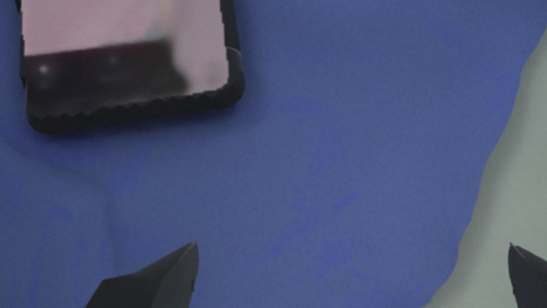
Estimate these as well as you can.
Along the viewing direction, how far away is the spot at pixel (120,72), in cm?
25.8 cm
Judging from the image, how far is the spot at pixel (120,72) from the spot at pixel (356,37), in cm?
8.3 cm
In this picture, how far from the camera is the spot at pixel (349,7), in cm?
26.7 cm
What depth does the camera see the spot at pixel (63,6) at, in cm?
26.7 cm
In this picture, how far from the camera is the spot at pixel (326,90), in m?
0.263 m
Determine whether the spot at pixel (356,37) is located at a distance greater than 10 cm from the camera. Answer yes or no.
Yes
